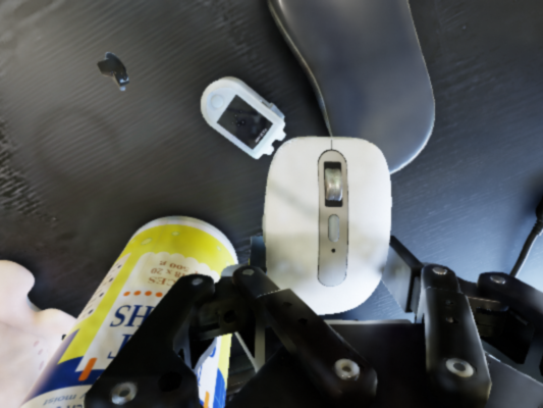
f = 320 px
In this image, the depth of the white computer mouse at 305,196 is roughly 13.7 cm.
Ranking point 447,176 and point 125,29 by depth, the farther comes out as point 447,176.
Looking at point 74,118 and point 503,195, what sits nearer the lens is point 74,118.
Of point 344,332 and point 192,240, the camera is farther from point 192,240.
